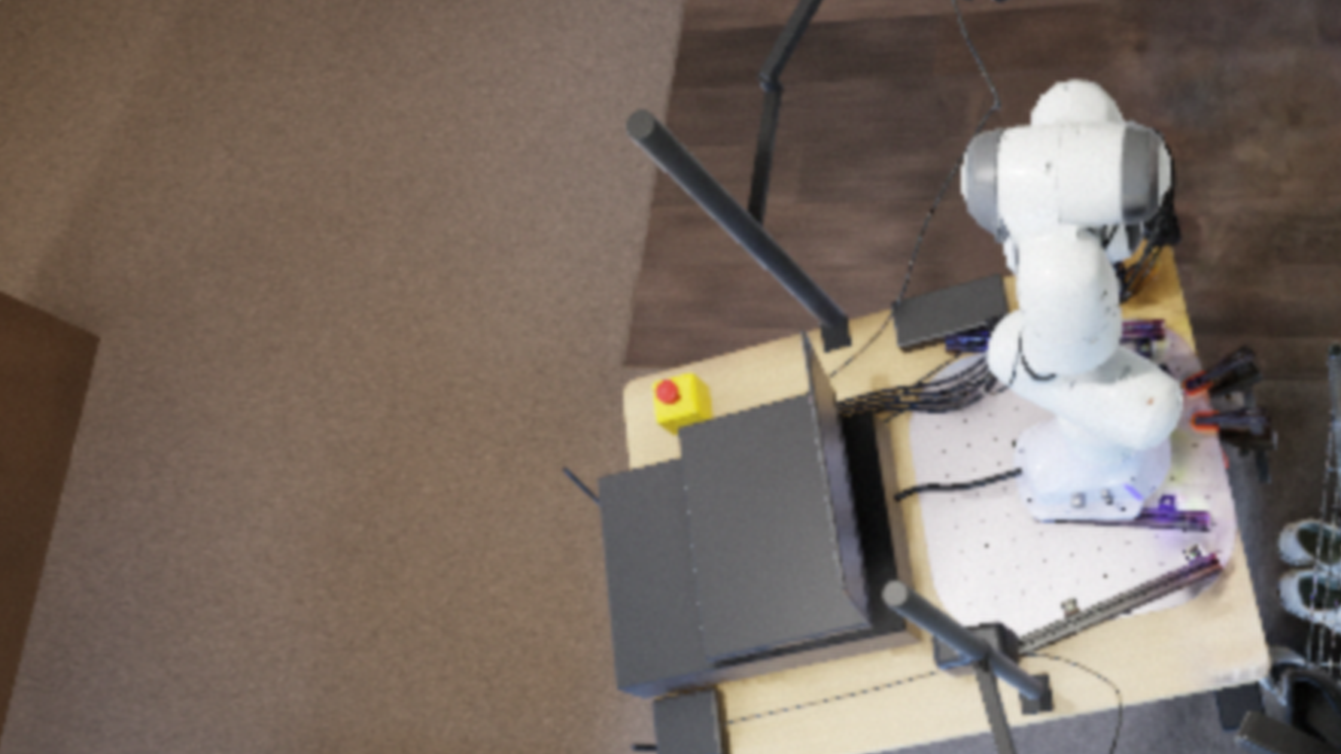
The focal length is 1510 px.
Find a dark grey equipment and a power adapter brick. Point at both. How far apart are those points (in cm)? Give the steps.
Dark grey equipment: pixel (755, 554), depth ~ 221.6 cm
Power adapter brick: pixel (916, 314), depth ~ 235.2 cm
Difference in the image plane ~ 44.5 cm
Depth difference = 235.2 - 221.6 = 13.6 cm
Distance = sqrt(difference in the image plane**2 + depth difference**2) = sqrt(44.5**2 + 13.6**2) = 46.5 cm
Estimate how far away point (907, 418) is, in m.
2.349
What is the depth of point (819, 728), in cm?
226.8
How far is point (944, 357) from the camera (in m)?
2.355
